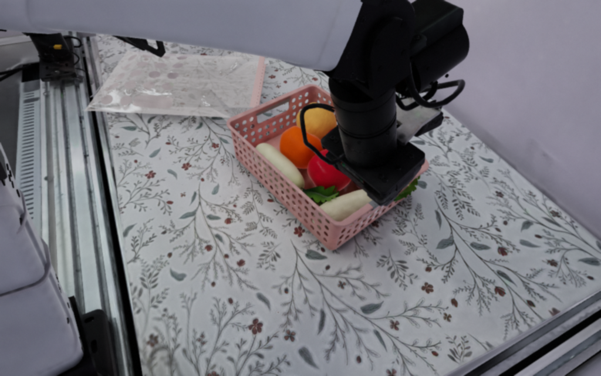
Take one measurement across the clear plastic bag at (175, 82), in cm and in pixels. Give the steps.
True size ≈ 34.9 cm
Edge pixels: (107, 78), (262, 88)
Size in the image = √((262 − 107)² + (88 − 78)²) = 155 px
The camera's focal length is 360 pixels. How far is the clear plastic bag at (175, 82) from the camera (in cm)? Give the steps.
Distance from the camera = focal length × true size / size in the image = 360 × 34.9 / 155 = 81.1 cm
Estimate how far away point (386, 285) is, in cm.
51.5
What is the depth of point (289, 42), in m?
0.20
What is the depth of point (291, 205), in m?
0.57
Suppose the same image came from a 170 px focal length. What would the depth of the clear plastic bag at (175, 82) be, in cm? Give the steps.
Distance from the camera = focal length × true size / size in the image = 170 × 34.9 / 155 = 38.3 cm
